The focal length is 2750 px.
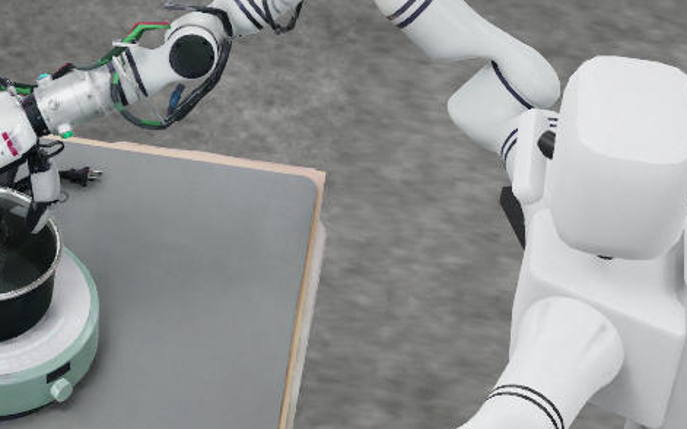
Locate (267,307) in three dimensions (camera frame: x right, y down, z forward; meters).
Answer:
(-0.093, 0.113, 3.365)

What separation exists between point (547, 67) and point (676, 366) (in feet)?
1.431

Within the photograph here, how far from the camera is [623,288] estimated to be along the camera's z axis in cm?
275.3

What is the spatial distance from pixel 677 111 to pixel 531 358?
0.280 metres

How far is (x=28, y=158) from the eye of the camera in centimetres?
302.3

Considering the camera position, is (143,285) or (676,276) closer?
(676,276)

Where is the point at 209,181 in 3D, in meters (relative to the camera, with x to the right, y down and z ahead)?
(-0.172, -0.042, 3.524)

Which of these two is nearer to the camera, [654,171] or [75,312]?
[654,171]

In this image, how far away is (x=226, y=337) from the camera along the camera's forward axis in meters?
3.318

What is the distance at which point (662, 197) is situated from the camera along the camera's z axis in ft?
8.615

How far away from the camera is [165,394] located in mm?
3237

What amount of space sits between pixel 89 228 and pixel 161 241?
9.1 centimetres

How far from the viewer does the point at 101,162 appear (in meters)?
3.528

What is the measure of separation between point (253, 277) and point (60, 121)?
0.480m

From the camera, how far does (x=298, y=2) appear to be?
2992mm

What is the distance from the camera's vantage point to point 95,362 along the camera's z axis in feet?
10.706

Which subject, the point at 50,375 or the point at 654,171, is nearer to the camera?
the point at 654,171
